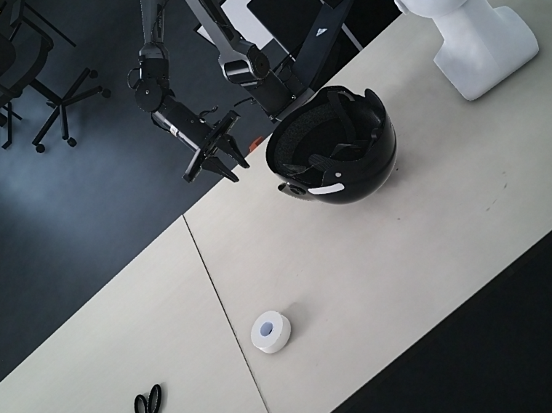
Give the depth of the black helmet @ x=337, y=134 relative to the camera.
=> 1.34 m
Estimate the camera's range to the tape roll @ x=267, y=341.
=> 1.21 m
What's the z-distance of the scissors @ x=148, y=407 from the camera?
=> 1.32 m
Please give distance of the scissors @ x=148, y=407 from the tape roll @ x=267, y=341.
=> 0.31 m
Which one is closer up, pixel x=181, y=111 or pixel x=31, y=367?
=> pixel x=181, y=111
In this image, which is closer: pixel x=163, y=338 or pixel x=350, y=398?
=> pixel x=350, y=398
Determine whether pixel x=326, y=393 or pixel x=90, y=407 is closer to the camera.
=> pixel x=326, y=393
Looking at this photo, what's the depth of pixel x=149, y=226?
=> 3.07 m
